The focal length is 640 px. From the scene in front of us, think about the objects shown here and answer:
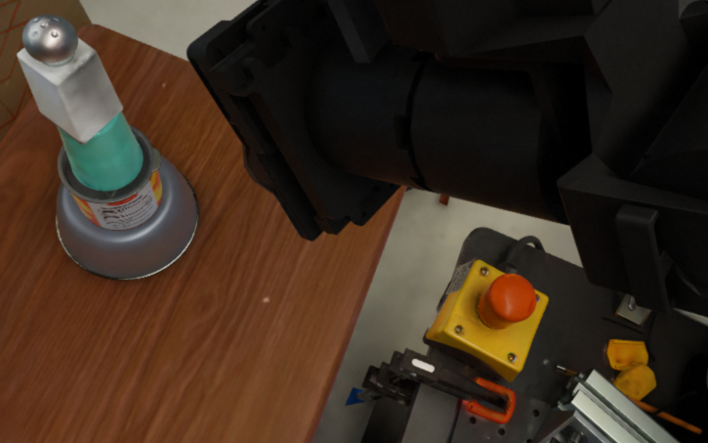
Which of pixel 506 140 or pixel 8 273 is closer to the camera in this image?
pixel 506 140

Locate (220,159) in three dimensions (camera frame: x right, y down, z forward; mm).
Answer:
(-123, -56, 592)

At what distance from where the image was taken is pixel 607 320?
1.971 ft

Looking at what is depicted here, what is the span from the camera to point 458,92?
7.48 inches

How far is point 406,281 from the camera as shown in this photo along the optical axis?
138.8 centimetres

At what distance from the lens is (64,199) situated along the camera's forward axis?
0.505 meters

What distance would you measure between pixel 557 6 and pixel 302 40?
11.5 cm

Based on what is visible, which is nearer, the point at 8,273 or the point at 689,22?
the point at 689,22

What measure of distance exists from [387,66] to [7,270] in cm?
43.7

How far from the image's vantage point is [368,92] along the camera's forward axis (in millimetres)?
218

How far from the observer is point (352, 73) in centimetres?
22.6

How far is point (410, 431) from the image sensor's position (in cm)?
53.6

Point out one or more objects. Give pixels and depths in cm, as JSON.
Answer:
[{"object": "yellow emergency stop box", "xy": [478, 318], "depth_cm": 52.2}, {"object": "white shaker", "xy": [49, 60], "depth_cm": 32.9}, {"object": "mint-green cup", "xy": [104, 155], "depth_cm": 41.3}, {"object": "grey metallic bowl", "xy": [149, 246], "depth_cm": 51.3}, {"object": "clamp", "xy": [498, 402], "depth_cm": 53.0}]

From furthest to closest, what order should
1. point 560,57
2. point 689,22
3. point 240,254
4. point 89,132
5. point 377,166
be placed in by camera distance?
point 240,254 → point 89,132 → point 377,166 → point 689,22 → point 560,57

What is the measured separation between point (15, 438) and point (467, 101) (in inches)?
17.91

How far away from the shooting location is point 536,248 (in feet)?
2.033

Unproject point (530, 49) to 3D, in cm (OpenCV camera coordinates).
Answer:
(4.1, -4.0, 14.8)

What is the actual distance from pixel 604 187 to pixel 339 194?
13.5cm
